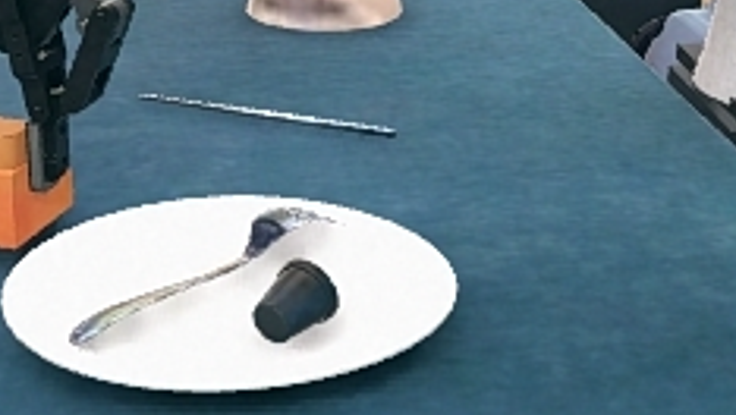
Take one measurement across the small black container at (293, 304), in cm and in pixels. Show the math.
True span ≈ 3.9 cm
Endpoints: (262, 336), (325, 273)
Span in pixels = √((325 − 262)² + (336 − 273)²) = 89 px
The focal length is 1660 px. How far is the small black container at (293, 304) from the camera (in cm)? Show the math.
Distance = focal length × true span ÷ span in pixels = 1660 × 3.9 ÷ 89 = 72.7 cm
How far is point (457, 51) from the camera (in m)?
1.18
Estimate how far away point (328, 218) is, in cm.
83.3
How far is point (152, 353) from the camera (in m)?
0.73
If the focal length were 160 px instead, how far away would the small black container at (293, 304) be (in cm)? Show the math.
Distance = focal length × true span ÷ span in pixels = 160 × 3.9 ÷ 89 = 7.0 cm
